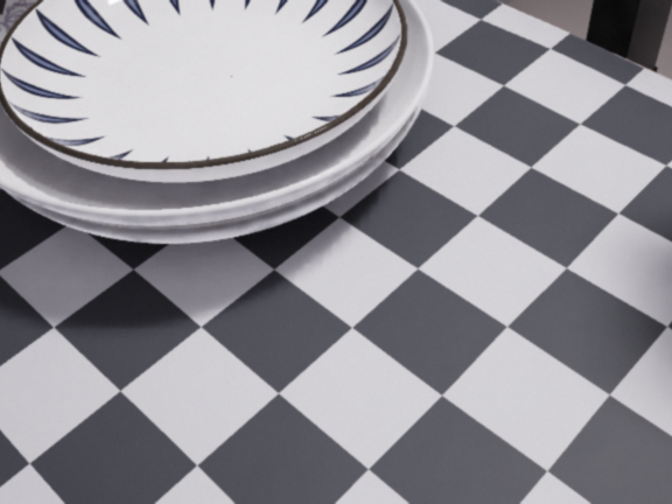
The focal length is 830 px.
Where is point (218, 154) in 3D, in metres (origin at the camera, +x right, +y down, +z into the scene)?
(-0.048, -0.040, 0.338)

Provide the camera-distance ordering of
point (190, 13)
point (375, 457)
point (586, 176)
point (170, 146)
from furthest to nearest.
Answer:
point (190, 13) > point (586, 176) > point (170, 146) > point (375, 457)

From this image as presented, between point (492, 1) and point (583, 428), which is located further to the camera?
point (492, 1)

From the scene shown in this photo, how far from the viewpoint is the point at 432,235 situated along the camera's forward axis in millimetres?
351

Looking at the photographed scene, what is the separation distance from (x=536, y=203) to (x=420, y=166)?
5.5cm

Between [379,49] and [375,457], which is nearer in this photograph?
[375,457]

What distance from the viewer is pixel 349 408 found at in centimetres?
29.8

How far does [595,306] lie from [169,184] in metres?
0.178

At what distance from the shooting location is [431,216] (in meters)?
0.358

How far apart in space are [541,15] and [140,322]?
184.0 cm

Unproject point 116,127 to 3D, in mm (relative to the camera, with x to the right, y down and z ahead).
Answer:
(-94, -53, 355)

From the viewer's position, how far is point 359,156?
312mm

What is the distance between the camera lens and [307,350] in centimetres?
31.6

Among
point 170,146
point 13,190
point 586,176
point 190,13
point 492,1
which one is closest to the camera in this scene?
point 13,190

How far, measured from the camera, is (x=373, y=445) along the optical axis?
0.288 meters

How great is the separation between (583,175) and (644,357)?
97 mm

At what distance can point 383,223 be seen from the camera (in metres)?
0.357

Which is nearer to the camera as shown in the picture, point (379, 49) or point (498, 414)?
point (498, 414)

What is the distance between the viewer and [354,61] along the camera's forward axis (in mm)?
376

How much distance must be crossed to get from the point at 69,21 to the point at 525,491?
296 mm

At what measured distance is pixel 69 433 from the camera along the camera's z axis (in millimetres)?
298

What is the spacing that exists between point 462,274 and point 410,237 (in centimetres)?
2.9

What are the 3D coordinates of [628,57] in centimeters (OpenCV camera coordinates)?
(28.2, -18.7, 79.6)
